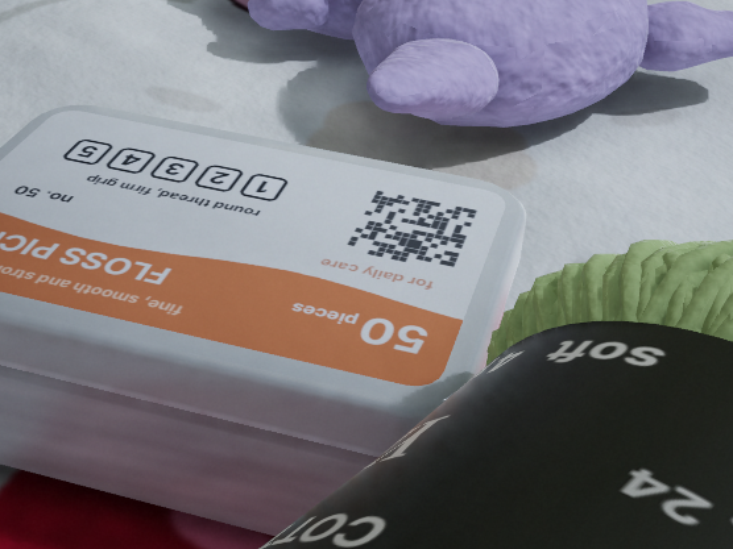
distance point (653, 348) to the floss pick case at (319, 313) (cm):
6
point (570, 292) camera distance (cm):
12
distance from camera to point (574, 62) (cm):
24
